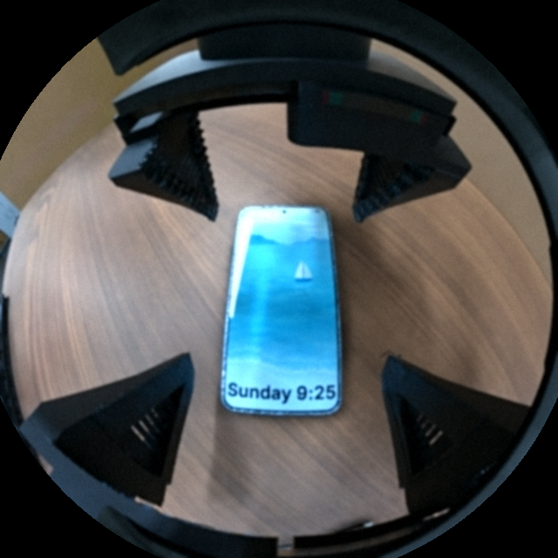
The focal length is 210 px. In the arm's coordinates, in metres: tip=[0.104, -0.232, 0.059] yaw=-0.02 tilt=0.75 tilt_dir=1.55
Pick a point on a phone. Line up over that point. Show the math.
Phone: at (262, 312)
Going straight down, the gripper lands at: (288, 368)
Error right in the image ≈ -0.016 m
Error up in the image ≈ 0.034 m
Image right, in the arm's axes = (cos(yaw), sin(yaw)) = (cos(-0.02), sin(-0.02)) = (1.000, -0.020)
Image up, in the arm's axes = (-sin(yaw), cos(yaw)) = (0.020, 1.000)
Move = error right × image right + error up × image up = -0.016 × (1.000, -0.020) + 0.034 × (0.020, 1.000) = (-0.015, 0.034) m
New position = tip + move = (0.104, -0.232) + (-0.015, 0.034) = (0.089, -0.198) m
Length of the move = √((-0.015)² + 0.034²) = 0.037 m
Lined up before the move (within 0.02 m)? 0.037 ≥ 0.02, so no
